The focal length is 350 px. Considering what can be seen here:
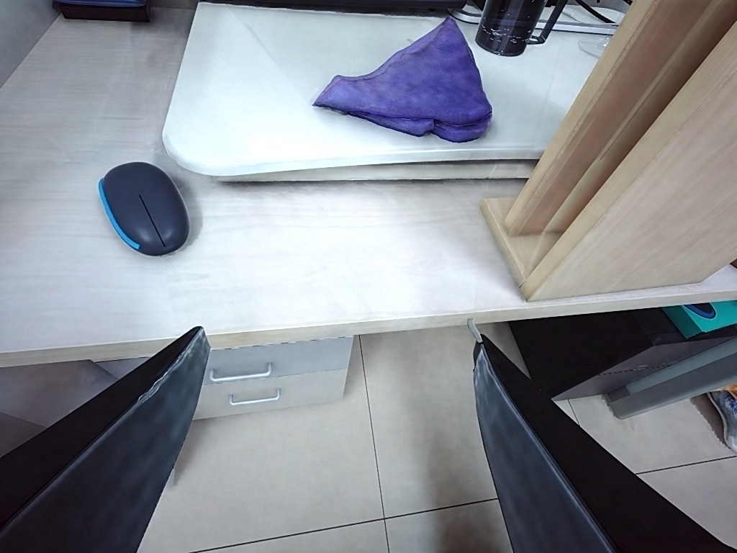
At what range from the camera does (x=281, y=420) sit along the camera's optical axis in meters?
0.933

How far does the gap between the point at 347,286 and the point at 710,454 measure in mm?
1329

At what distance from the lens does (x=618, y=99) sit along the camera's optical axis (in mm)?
242

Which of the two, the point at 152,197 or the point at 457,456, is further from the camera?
the point at 457,456

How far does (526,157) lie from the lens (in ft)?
1.193

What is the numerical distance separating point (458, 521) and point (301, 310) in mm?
844

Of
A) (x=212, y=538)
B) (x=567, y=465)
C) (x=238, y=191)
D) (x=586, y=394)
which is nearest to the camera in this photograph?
(x=567, y=465)

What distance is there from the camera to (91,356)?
26.8cm

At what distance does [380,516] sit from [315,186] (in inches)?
32.30

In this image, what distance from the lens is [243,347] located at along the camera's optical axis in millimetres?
574

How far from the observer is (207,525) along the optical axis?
0.791 meters

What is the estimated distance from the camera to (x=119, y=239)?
308mm

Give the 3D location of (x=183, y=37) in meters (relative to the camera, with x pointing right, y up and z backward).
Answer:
(-0.278, 0.360, -0.525)

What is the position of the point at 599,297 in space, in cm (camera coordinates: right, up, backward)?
(22.0, -2.0, -33.2)

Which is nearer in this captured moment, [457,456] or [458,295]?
[458,295]

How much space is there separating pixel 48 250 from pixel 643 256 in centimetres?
49.6

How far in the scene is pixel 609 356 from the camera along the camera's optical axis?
0.787 m
